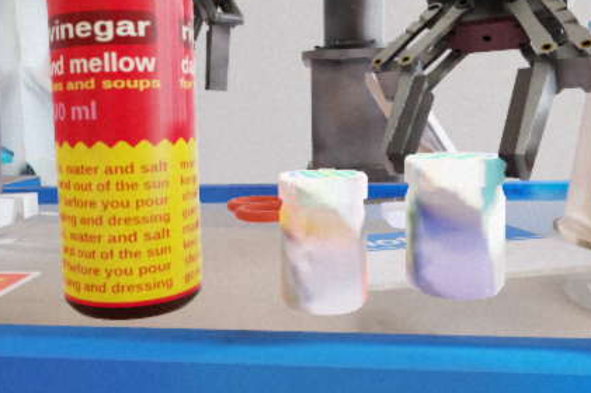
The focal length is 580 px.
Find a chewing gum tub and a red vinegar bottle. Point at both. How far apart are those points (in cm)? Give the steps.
Chewing gum tub: at (444, 221), depth ≈ 29.1 cm
Red vinegar bottle: at (142, 212), depth ≈ 31.4 cm
Gap across the image ≈ 15.7 cm
Depth gap = 31.4 - 29.1 = 2.3 cm
Total distance = √(gap across the image² + depth gap²) = √(15.7² + 2.3²) = 15.9 cm
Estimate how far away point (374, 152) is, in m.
0.917
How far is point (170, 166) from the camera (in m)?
0.321
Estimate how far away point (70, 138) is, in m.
0.315
